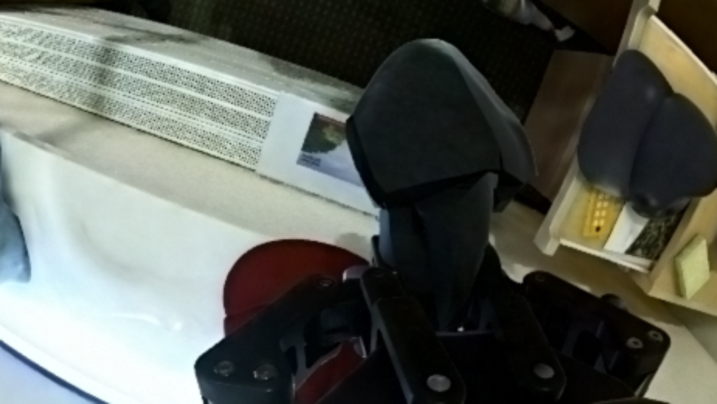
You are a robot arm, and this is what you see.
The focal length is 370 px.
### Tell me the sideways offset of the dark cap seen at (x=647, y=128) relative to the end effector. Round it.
Right by 36 cm.

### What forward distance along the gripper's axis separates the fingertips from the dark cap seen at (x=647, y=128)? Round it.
21 cm.

